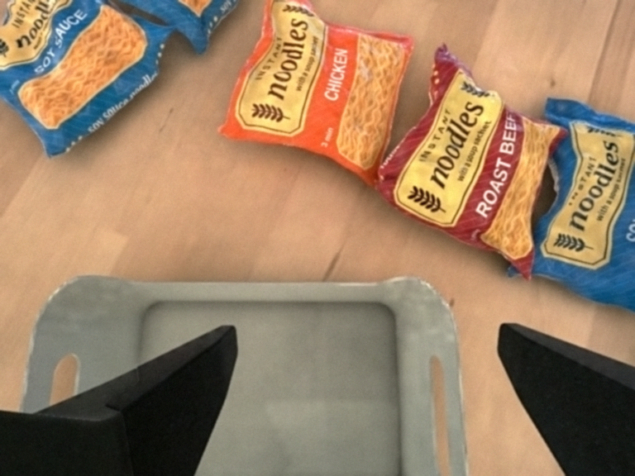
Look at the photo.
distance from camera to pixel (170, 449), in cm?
7.2 centimeters

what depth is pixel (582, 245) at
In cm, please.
23.3 centimeters

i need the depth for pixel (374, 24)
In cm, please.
29.1 centimeters

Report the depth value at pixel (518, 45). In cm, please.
28.8 centimeters

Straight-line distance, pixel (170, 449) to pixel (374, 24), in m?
0.323 meters

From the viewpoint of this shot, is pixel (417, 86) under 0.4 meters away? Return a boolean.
True

